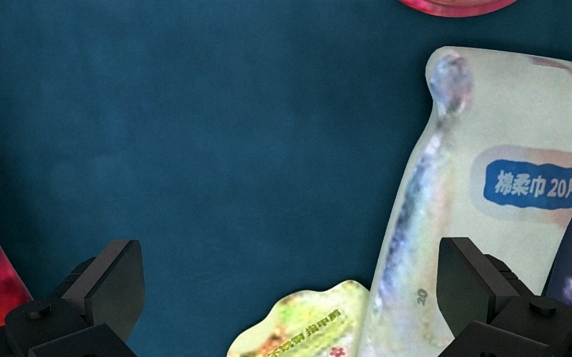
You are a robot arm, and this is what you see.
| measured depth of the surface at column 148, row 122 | 23.5 cm |
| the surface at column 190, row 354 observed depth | 27.3 cm |
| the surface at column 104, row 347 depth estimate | 8.3 cm |
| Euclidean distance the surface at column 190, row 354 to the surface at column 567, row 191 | 20.7 cm |
